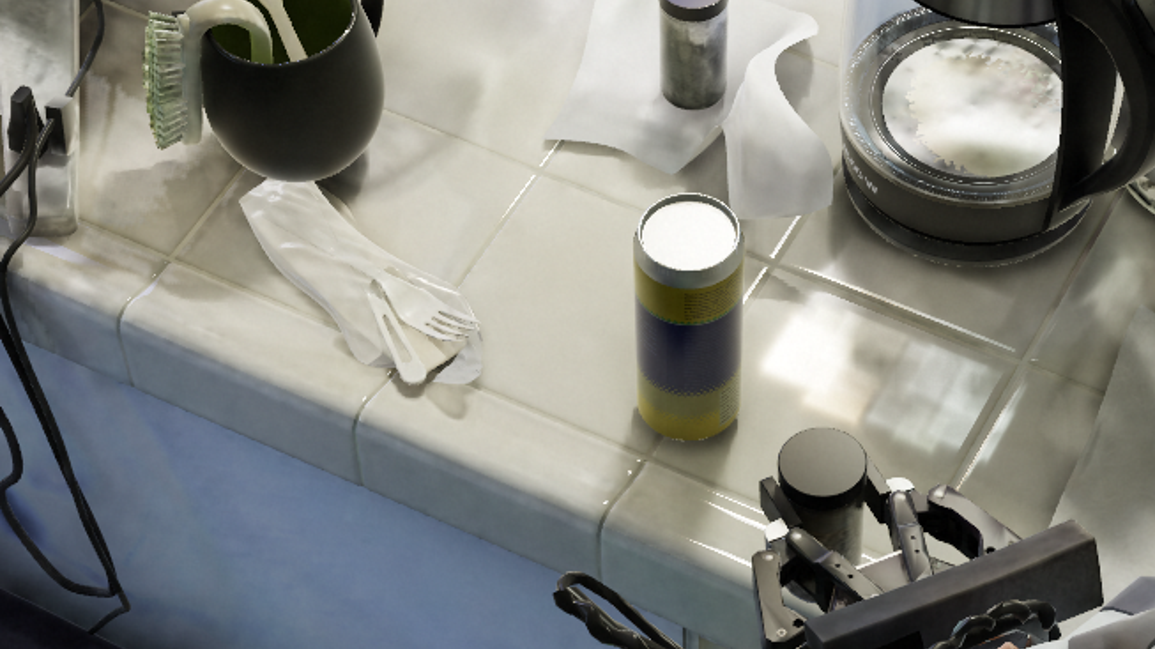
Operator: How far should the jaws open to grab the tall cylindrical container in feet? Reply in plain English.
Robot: Something like 0.2 feet.
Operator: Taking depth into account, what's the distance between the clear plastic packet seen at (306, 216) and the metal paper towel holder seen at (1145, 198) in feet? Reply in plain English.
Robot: The distance is about 1.6 feet.
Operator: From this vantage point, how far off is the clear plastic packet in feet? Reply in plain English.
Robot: Depth: 5.3 feet.
